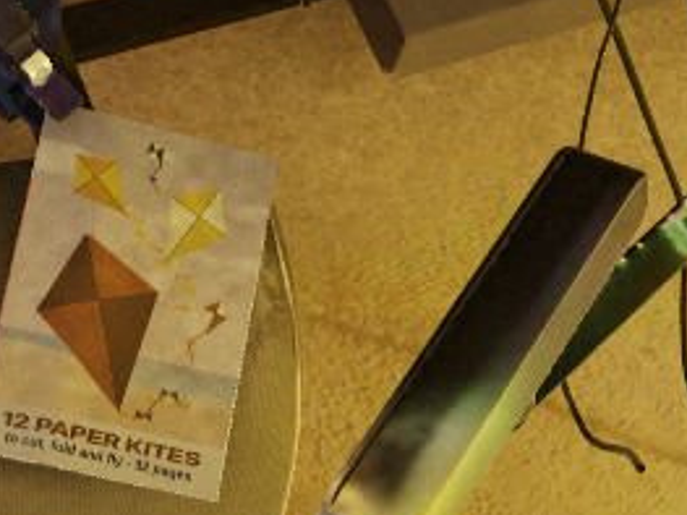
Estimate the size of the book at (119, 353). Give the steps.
Physical size ≈ 22.8 cm
Edges: (92, 475), (169, 131)
Size in pixels = √((169 - 92)² + (475 - 131)²) = 353 px
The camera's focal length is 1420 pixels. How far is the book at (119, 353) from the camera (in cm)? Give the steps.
Distance from the camera = focal length × physical size / size in pixels = 1420 × 22.8 / 353 = 91.7 cm
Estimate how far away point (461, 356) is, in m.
0.47
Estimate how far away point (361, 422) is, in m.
1.64
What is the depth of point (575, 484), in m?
1.65
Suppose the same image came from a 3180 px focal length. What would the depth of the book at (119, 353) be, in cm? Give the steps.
Distance from the camera = focal length × physical size / size in pixels = 3180 × 22.8 / 353 = 205.4 cm
